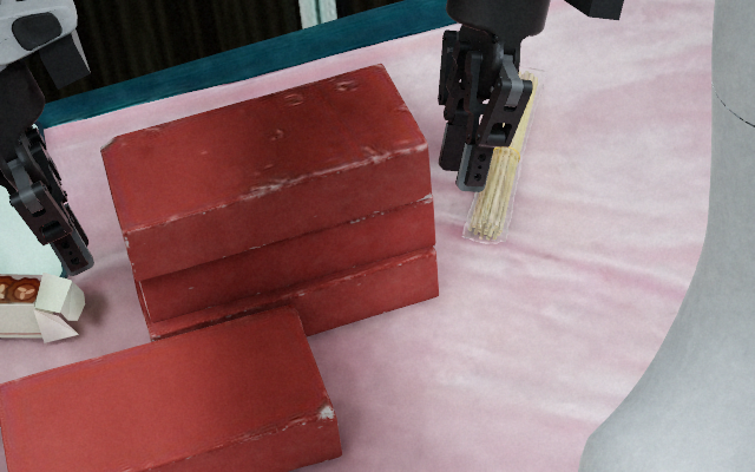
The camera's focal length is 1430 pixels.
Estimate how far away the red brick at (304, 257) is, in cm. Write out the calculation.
True size ~ 23.7 cm
Edges: (145, 305), (434, 219)
Apparent size = sqrt((434 - 145)**2 + (305 - 219)**2) = 302 px
Distance from the camera = focal length * true size / apparent size = 1430 * 23.7 / 302 = 112.2 cm
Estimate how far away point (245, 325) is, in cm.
111.7
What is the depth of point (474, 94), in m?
1.060
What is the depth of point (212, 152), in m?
1.100
